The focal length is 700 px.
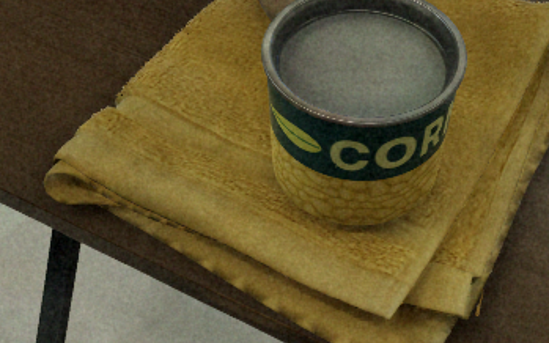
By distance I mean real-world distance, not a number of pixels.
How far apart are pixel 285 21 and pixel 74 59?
0.497 feet

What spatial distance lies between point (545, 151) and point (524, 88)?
0.028m

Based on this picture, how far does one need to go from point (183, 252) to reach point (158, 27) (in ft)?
0.455

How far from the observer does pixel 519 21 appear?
0.963 ft

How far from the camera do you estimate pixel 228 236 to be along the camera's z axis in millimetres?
255

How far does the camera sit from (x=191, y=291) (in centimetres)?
27.3

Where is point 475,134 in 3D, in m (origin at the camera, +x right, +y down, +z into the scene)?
(0.083, -0.015, 0.280)

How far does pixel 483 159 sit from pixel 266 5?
109 mm

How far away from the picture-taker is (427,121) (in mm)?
212

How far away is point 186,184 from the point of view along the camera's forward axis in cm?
26.9

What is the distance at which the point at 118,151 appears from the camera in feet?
0.923

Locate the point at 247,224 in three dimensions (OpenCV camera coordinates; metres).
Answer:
(-0.009, 0.019, 0.254)

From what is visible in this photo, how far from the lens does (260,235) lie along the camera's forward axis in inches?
9.86

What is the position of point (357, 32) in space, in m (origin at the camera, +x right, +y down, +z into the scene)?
(0.029, -0.048, 0.240)

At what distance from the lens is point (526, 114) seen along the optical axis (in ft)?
0.948

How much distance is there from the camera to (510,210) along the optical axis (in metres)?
0.265
